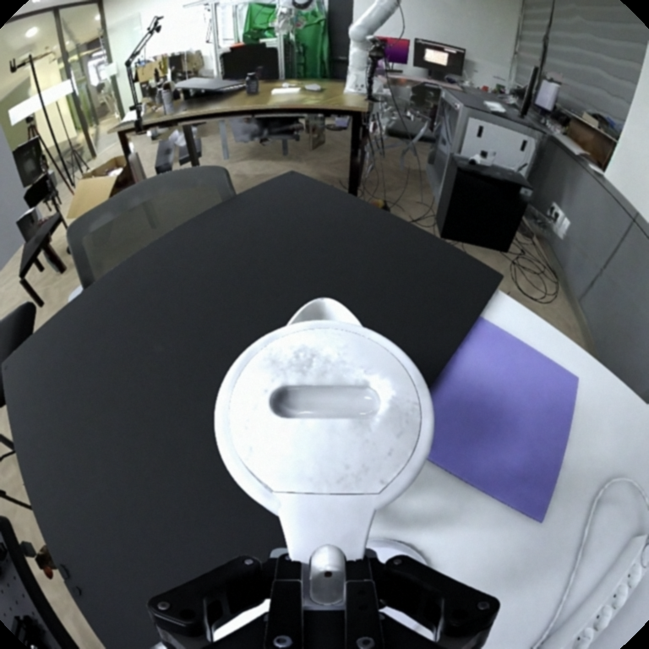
The white electric kettle at 349,389 is at a depth of 166 mm.
In camera coordinates, the kettle cord at 581,548 has a depth of 223 mm.
Of the spot at 571,559 and the spot at 253,460, the one nearer the lens is the spot at 253,460.
When the spot at 379,564 and the spot at 488,559 are compared by camera distance, the farther is the spot at 488,559.
Seen from the camera, the spot at 497,514 lies at a depth of 283 mm.
In camera coordinates, the spot at 156,538 has a depth of 255 mm.
The kettle cord at 581,548 and the white electric kettle at 349,389 are 438 mm apart.
Measured from the camera, the spot at 588,490 is 277 mm away.
